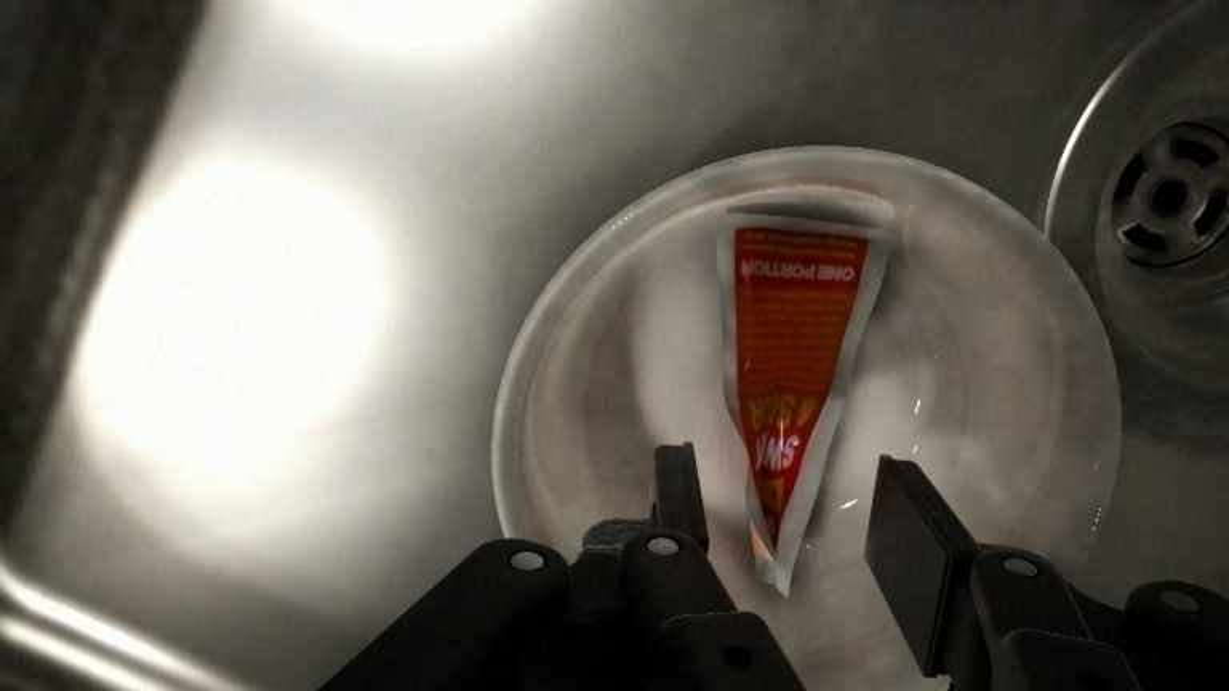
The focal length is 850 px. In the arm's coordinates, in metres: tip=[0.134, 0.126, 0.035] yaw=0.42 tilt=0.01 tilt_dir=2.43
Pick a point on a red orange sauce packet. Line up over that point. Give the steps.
Red orange sauce packet: at (781, 307)
Spot straight below the gripper: (756, 431)
Error right in the picture ≈ 0.003 m
Error up in the picture ≈ 0.031 m
Picture right, in the arm's axes = (cos(yaw), sin(yaw)) = (cos(0.42), sin(0.42)) = (0.913, 0.408)
Picture up, in the arm's axes = (-sin(yaw), cos(yaw)) = (-0.408, 0.913)
Move = error right × picture right + error up × picture up = 0.003 × (0.913, 0.408) + 0.031 × (-0.408, 0.913) = (-0.010, 0.030) m
Goal = tip + move = (0.134, 0.126) + (-0.010, 0.030) = (0.124, 0.156) m
Length of the move = √((-0.010)² + 0.030²) = 0.032 m
Lined up before moving (within 0.02 m)? 0.032 ≥ 0.02, so no
